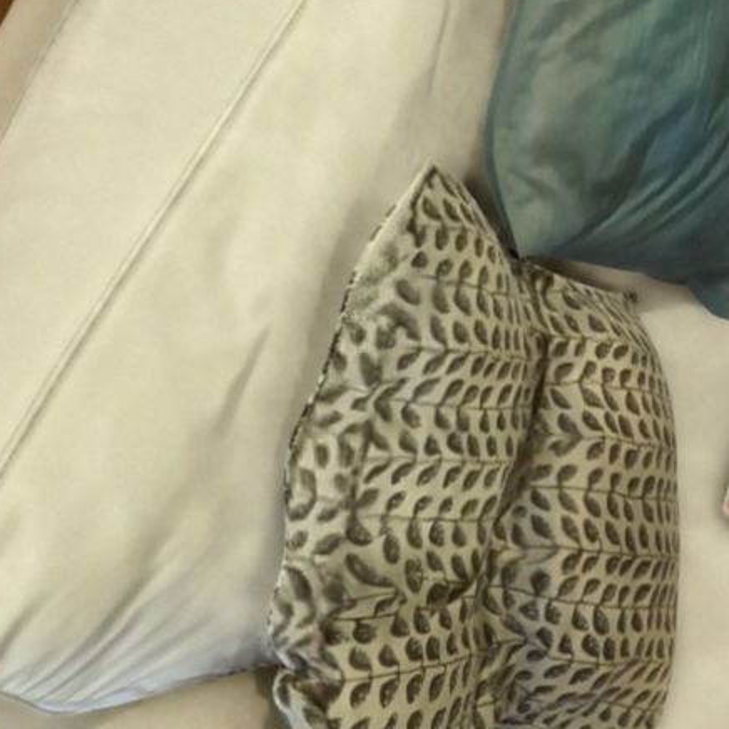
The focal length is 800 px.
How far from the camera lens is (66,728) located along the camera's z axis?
1.808 feet

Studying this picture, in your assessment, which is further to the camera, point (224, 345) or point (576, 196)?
point (576, 196)

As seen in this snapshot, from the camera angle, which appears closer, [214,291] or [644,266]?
[214,291]

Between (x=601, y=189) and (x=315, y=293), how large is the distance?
0.845 ft

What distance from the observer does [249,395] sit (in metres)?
0.504

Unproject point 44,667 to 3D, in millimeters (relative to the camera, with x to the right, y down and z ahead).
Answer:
(-183, 173, 436)

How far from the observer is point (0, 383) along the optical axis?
15.96 inches

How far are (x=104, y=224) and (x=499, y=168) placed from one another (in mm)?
320

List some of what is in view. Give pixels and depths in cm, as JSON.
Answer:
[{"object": "teal pillow", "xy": [659, 117], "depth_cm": 65.4}, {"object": "leaf patterned pillow", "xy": [515, 387], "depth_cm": 61.2}]

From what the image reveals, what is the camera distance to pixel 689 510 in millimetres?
751

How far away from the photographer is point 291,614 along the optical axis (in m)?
0.525

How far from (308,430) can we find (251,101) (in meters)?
0.216

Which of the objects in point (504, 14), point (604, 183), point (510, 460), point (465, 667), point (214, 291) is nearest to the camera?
point (214, 291)

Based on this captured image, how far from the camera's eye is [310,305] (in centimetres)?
55.0

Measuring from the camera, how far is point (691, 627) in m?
0.728

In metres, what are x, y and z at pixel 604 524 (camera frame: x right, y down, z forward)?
(0.179, 0.121, 0.625)

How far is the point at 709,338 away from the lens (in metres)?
0.792

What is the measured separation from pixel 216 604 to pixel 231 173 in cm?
29.3
